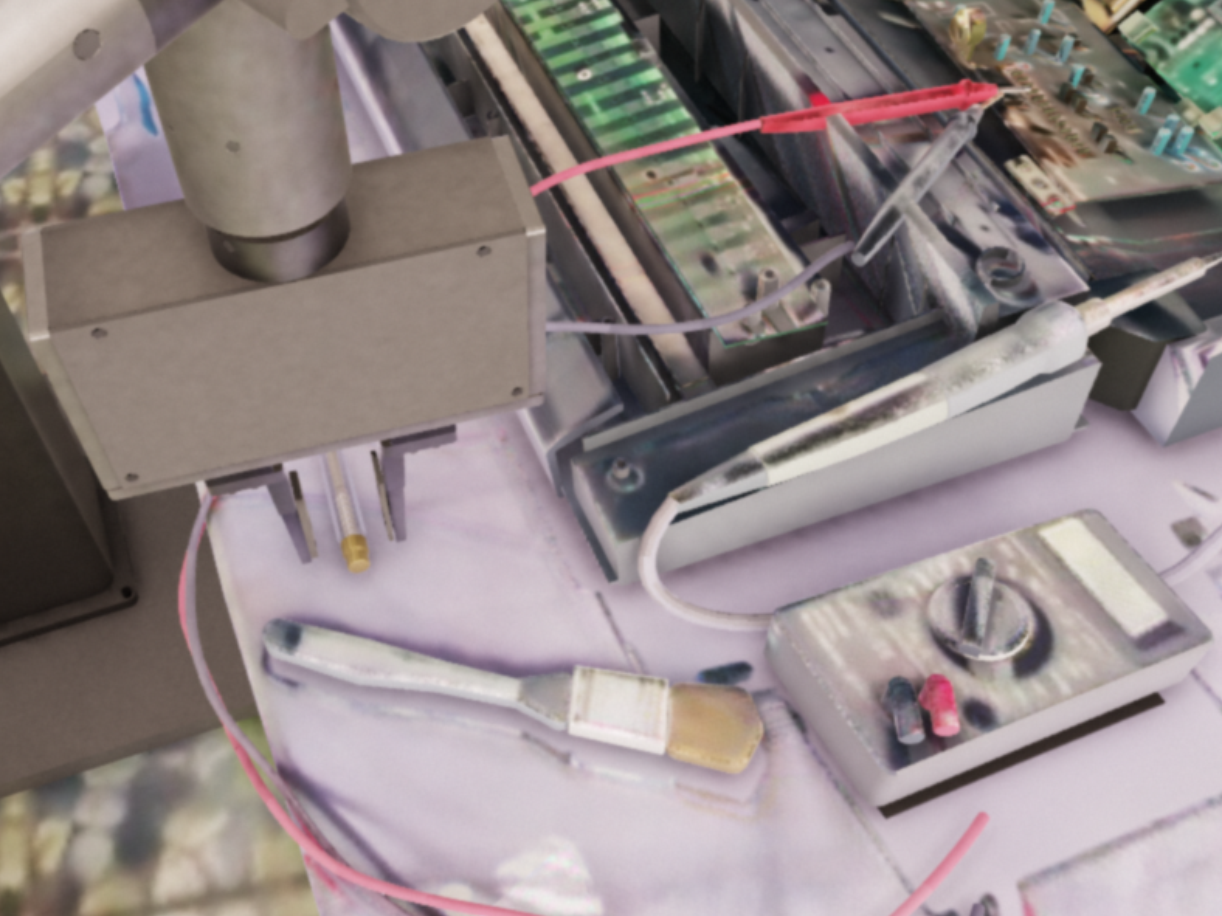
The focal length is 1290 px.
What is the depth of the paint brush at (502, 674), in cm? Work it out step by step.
Physical size ≈ 18.8 cm
Endpoints: (273, 619), (761, 736)
Size in the image = sqrt((761 - 273)^2 + (736 - 619)^2) = 502 px
Depth = focal length * physical size / size in the image = 1290 * 18.8 / 502 = 48.3 cm
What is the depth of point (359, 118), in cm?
68.7
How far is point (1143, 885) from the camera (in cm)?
43.5
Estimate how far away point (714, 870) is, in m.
0.446
